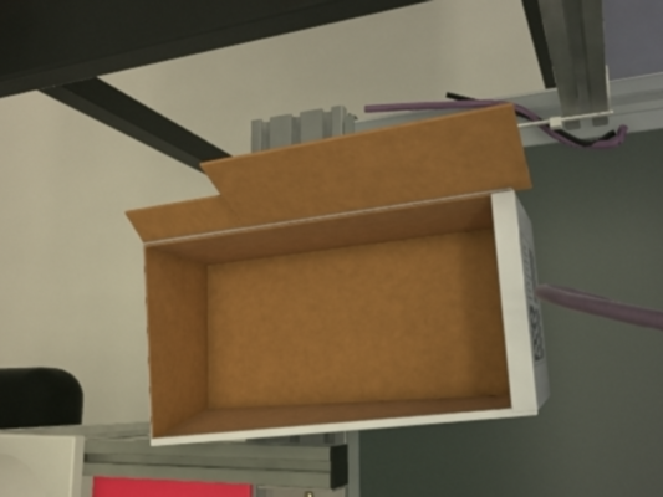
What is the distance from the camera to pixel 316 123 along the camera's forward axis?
23.97 inches

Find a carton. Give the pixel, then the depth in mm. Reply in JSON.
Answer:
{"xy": [380, 288], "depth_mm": 551}

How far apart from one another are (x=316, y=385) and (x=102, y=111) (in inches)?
23.08

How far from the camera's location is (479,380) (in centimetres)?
50.9

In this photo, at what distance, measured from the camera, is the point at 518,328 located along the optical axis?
1.369 ft

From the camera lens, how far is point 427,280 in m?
0.537

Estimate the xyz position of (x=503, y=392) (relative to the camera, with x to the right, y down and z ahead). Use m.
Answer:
(0.123, 0.103, 0.501)

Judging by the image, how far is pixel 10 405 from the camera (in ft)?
2.972

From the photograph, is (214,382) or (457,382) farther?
(214,382)

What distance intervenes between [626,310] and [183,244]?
369 mm

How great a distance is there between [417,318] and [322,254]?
0.097 m

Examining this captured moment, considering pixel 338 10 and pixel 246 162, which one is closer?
pixel 246 162

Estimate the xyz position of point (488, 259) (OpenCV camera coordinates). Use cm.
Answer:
(11.7, 0.8, 52.3)

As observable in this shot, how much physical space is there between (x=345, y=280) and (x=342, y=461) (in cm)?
14.1

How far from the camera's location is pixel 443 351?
0.523 metres

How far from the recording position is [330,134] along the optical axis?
61.2cm

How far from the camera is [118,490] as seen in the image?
0.611 m

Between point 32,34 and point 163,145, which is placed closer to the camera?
point 32,34
